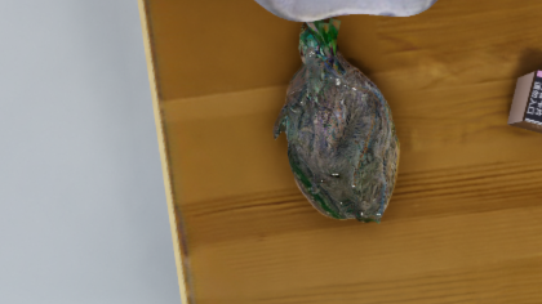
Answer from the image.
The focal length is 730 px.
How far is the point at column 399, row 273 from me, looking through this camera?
12.8 in
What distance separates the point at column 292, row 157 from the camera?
12.2 in
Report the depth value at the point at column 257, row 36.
12.8 in
